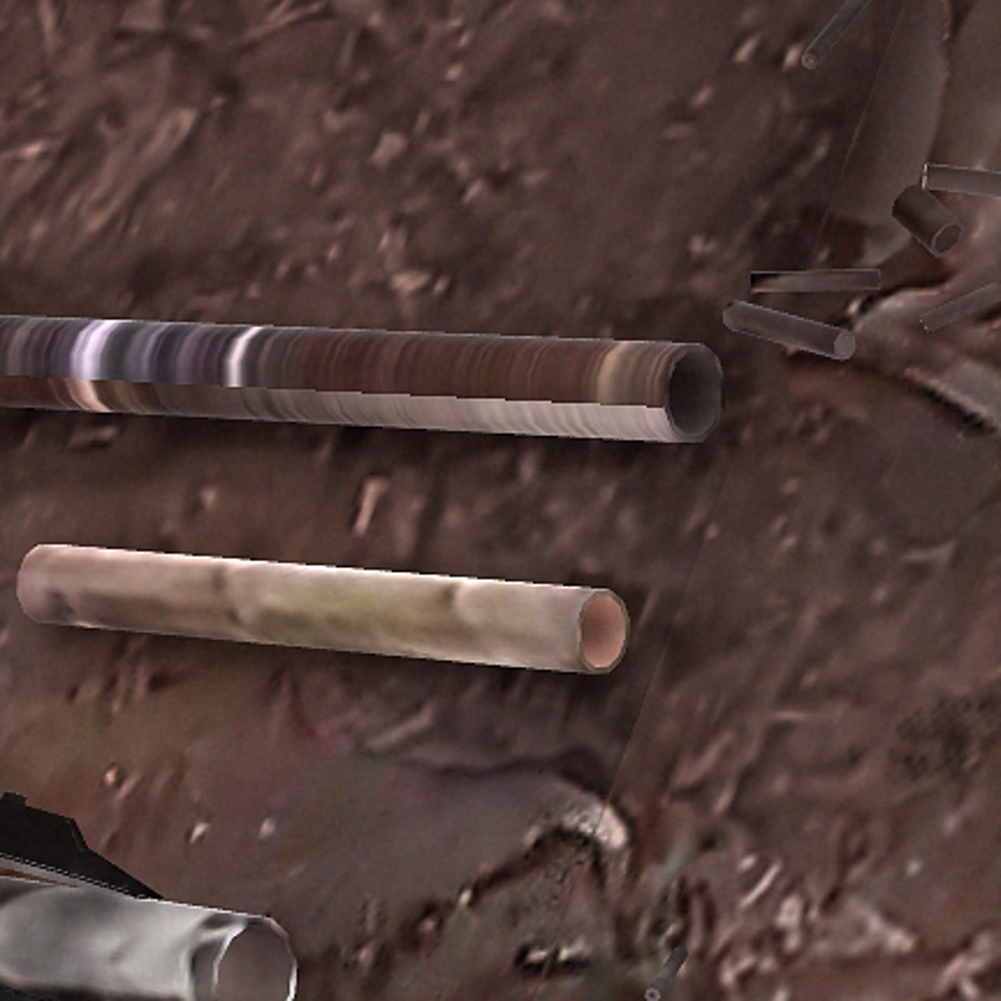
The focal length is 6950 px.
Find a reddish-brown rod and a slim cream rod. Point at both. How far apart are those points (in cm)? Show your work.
Reddish-brown rod: pixel (652, 402), depth ≈ 150.2 cm
Slim cream rod: pixel (381, 617), depth ≈ 152.3 cm
Offset across the image ≈ 7.4 cm
Depth offset = 152.3 - 150.2 = 2.1 cm
Total distance = √(offset across the image² + depth offset²) = √(7.4² + 2.1²) = 7.7 cm
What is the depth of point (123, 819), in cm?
156.6
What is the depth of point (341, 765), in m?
1.533
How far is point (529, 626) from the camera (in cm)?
149.4
